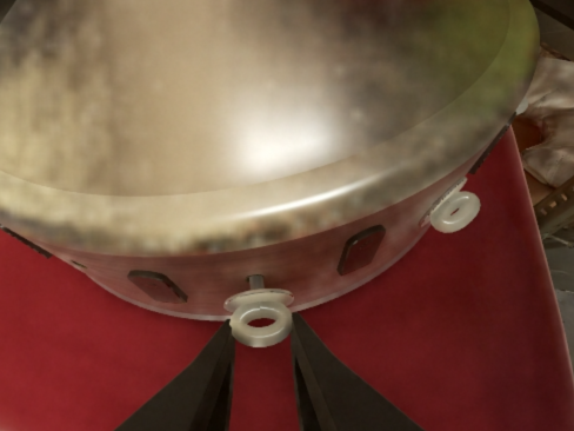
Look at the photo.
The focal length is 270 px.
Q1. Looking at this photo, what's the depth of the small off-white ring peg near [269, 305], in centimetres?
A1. Approx. 10.2 centimetres.

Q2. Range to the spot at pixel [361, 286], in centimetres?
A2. Approx. 16.8 centimetres.

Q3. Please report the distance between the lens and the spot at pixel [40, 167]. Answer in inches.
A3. Approx. 3.5 inches.

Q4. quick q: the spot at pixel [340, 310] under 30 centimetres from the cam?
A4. Yes.

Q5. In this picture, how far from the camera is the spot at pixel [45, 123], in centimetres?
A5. Approx. 9.0 centimetres.

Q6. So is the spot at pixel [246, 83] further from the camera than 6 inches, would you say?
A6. No.

